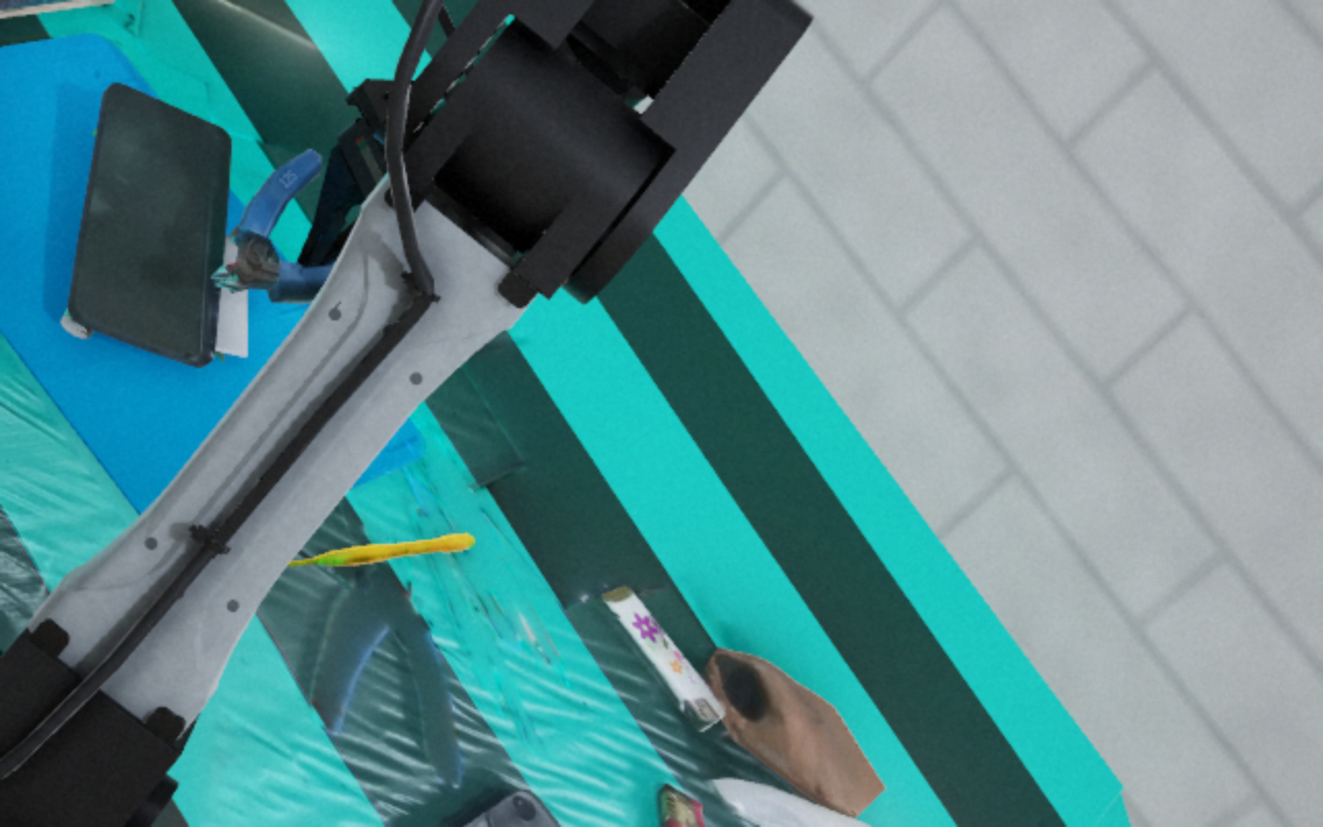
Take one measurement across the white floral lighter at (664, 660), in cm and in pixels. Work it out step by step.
Real size ≈ 8.6 cm
Endpoints: (608, 591), (714, 723)
Size in pixels = √((714 − 608)² + (723 − 591)²) = 169 px
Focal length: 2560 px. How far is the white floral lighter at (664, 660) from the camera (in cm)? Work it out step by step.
Depth = focal length × real size ÷ size in pixels = 2560 × 8.6 ÷ 169 = 130.3 cm
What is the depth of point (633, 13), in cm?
86.7
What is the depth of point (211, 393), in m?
1.22
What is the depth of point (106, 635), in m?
0.84
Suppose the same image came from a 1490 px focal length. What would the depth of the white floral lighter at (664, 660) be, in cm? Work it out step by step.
Depth = focal length × real size ÷ size in pixels = 1490 × 8.6 ÷ 169 = 75.8 cm
